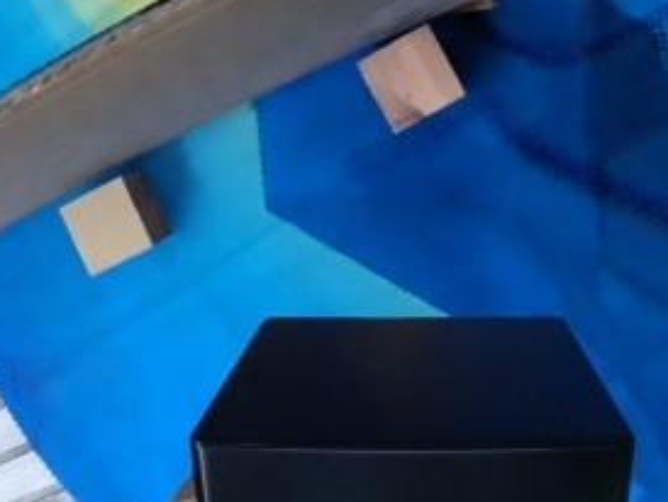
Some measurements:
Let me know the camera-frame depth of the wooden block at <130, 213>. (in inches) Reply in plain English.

The distance between the lens and the wooden block at <130, 213> is 18.7 inches.

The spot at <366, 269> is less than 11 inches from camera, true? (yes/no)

No.

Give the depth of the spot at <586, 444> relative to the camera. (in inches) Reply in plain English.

From the lens, the spot at <586, 444> is about 4.7 inches away.

